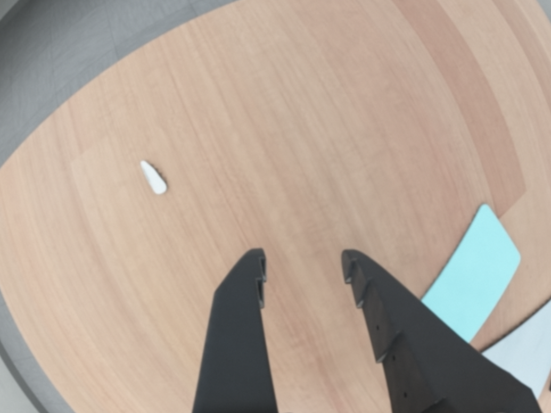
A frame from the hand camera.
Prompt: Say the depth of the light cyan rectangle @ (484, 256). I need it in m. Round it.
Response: 0.13 meters

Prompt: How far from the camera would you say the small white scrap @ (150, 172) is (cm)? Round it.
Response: 12 centimeters

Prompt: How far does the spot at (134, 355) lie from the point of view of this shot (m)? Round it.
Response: 0.13 meters

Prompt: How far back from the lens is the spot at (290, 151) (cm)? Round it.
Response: 12 centimeters

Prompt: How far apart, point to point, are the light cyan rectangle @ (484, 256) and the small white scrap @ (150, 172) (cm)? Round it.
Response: 21 centimeters

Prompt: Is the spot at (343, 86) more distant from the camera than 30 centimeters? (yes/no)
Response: No

